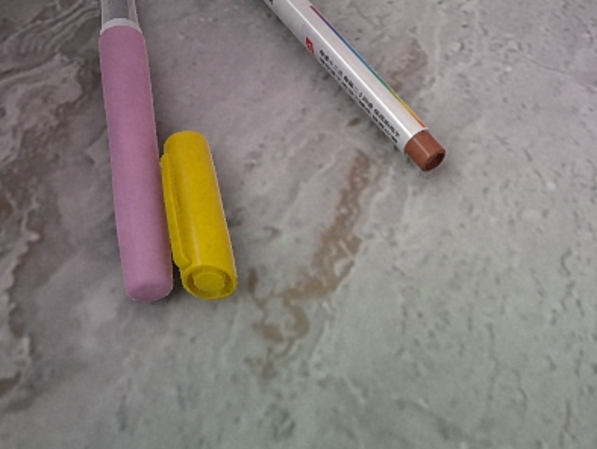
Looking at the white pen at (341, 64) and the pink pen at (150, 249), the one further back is the white pen.
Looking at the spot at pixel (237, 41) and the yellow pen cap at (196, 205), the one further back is the spot at pixel (237, 41).
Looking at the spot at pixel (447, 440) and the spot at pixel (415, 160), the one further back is the spot at pixel (415, 160).
